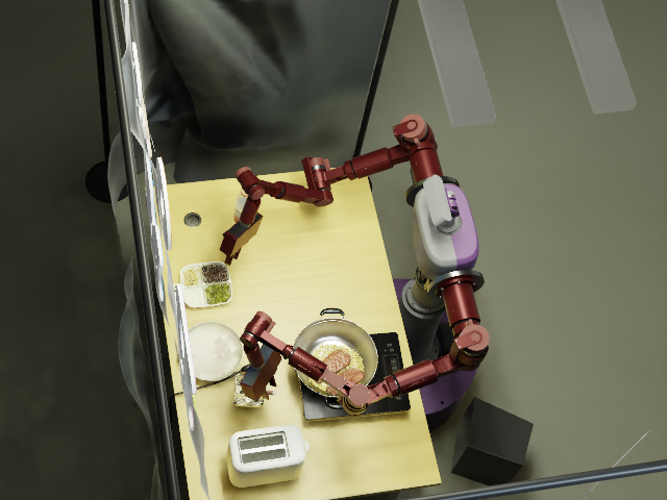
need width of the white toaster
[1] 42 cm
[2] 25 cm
[2] 25 cm

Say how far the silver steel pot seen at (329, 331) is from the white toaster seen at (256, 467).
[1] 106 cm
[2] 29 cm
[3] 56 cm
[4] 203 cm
[3] 56 cm

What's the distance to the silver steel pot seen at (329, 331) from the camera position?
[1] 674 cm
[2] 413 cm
[2] 413 cm

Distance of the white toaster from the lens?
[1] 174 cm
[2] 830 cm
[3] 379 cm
[3] 379 cm

